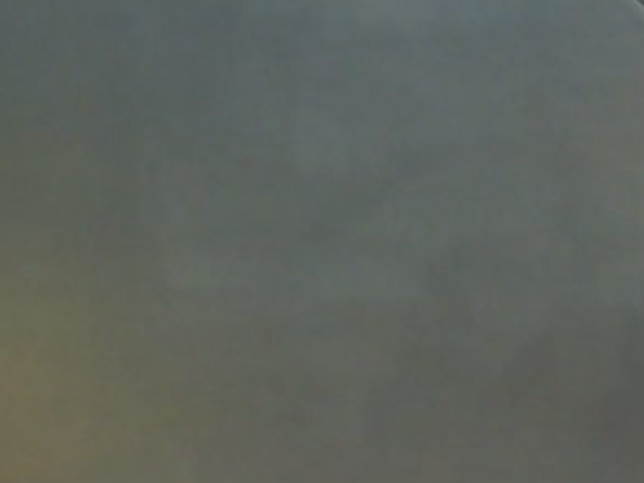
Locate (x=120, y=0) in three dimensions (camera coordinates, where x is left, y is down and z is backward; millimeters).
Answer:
(14, -17, -69)

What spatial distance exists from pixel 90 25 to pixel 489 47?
0.03m

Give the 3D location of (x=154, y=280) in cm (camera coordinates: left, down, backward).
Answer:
(1.2, 0.3, -7.3)

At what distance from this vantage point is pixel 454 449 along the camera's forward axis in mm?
76

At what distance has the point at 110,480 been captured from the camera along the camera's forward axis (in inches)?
3.03

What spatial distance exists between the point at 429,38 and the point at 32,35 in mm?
28

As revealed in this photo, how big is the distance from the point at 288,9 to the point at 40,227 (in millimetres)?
24

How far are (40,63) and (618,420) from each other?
5.0 centimetres

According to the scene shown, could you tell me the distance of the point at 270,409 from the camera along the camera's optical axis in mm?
76

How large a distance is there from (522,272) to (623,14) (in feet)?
0.07

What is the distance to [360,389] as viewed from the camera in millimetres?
75

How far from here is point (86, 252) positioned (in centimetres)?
7.3

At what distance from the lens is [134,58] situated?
0.229 feet

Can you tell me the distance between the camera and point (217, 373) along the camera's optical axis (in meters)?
0.07

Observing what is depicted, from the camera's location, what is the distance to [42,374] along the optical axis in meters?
0.07

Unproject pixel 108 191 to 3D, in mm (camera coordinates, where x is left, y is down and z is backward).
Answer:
(15, -4, -72)

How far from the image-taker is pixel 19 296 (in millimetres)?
74
